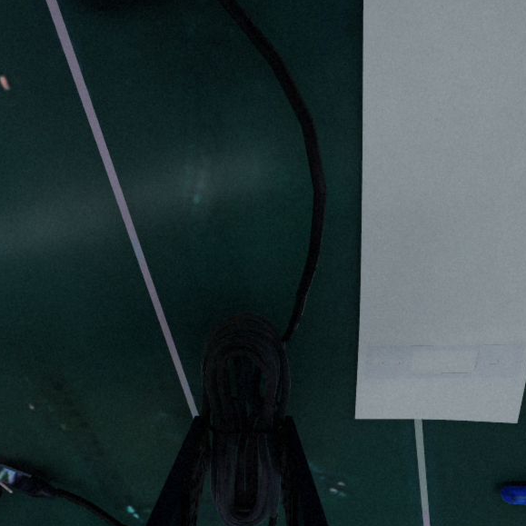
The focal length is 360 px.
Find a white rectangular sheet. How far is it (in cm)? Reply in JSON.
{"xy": [500, 372], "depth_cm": 19.7}
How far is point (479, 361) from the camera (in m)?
0.194
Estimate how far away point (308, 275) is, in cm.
12.0
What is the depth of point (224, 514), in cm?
17.8
